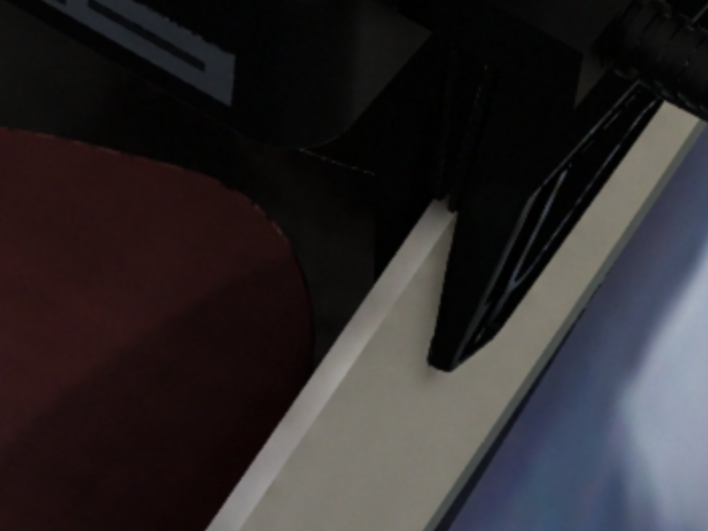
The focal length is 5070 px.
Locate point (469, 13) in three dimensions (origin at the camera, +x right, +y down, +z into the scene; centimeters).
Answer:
(1.0, -2.3, 45.8)

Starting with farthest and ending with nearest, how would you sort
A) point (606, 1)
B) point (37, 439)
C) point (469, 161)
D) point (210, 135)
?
point (210, 135)
point (37, 439)
point (469, 161)
point (606, 1)

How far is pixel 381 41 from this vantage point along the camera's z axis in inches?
18.28

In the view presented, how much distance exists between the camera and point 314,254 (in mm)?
620

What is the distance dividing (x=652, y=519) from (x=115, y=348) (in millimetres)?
99

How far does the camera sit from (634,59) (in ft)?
1.50

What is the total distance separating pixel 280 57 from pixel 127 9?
0.66 inches

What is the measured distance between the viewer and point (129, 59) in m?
0.47

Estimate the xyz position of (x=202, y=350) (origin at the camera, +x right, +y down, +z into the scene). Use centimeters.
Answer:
(-1.7, 1.0, 57.3)

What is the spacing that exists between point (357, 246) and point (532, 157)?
85mm

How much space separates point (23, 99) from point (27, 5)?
158mm

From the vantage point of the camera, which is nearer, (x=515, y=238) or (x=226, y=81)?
(x=226, y=81)

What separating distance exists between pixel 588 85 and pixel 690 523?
0.20 meters

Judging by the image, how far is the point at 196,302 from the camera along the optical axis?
574 millimetres

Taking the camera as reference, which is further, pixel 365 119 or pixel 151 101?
pixel 151 101

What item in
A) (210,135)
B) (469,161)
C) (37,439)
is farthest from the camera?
(210,135)

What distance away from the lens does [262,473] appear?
0.54 meters

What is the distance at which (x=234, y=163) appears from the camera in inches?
24.64

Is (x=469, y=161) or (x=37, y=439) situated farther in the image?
(x=37, y=439)

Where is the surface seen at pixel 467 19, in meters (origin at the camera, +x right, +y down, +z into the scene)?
(0.010, -0.022, 0.459)

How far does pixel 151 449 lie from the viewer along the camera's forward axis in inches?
22.61

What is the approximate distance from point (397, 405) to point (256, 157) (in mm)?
68

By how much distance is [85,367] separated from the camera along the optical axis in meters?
0.58
